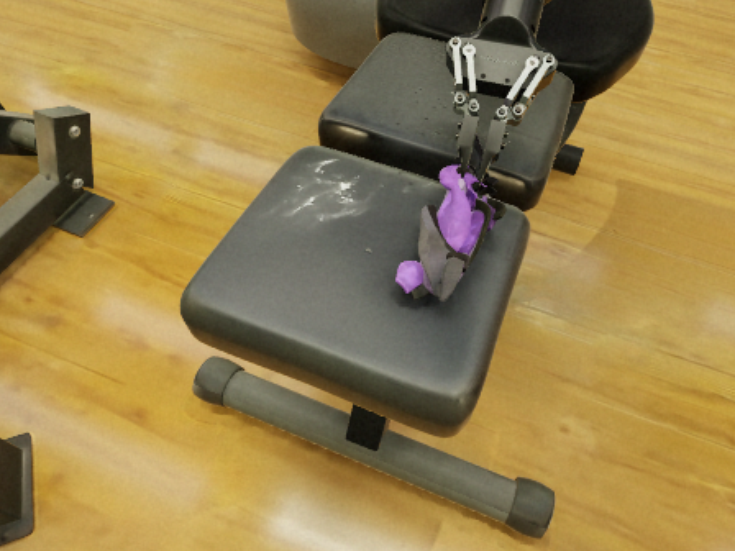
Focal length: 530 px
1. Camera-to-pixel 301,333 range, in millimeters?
about 380 millimetres
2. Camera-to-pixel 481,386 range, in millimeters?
about 365 millimetres
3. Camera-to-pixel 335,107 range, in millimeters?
about 535 millimetres
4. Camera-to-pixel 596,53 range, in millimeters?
about 618 millimetres
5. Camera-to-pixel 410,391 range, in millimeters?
about 356 millimetres
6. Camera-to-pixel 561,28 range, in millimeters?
about 645 millimetres
